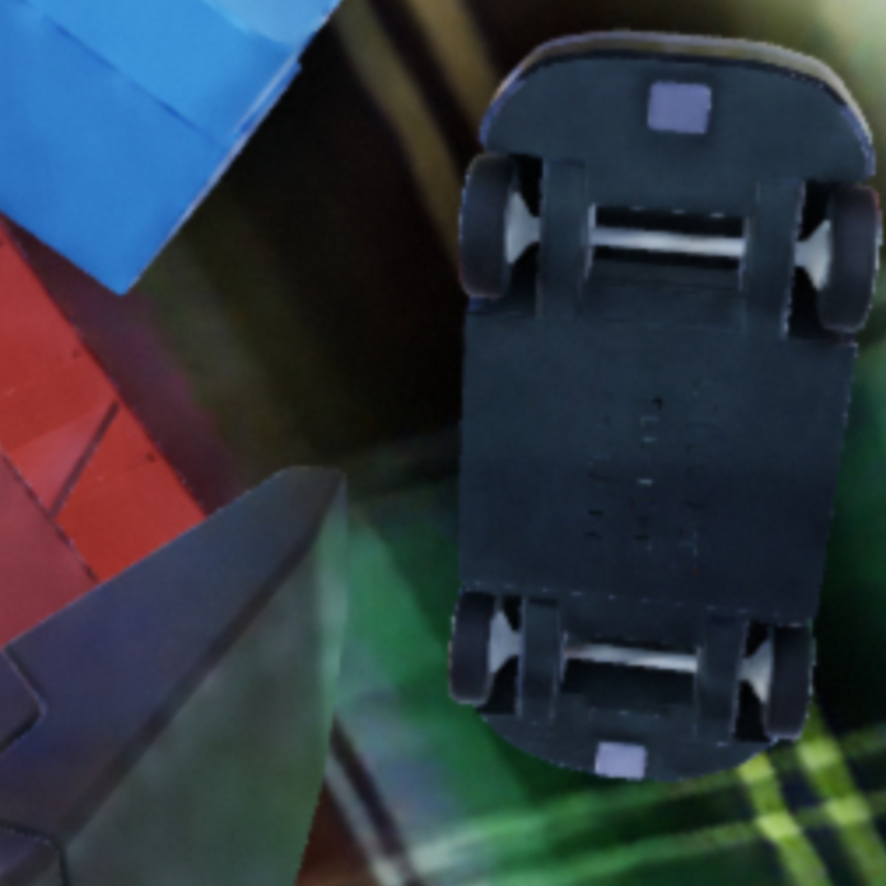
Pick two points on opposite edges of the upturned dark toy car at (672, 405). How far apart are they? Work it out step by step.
Real size ≈ 2.7 cm
Edges: (463, 401), (847, 410)
Size in pixels = √((847 - 463)² + (410 - 401)²) = 384 px
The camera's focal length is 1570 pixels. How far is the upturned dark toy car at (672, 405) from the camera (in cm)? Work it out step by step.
Depth = focal length · real size / size in pixels = 1570 · 2.7 / 384 = 11.0 cm
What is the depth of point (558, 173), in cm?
10.4
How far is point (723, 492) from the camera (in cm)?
11.4
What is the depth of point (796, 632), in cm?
12.1
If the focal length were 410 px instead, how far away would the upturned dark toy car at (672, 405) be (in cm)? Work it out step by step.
Depth = focal length · real size / size in pixels = 410 · 2.7 / 384 = 2.9 cm
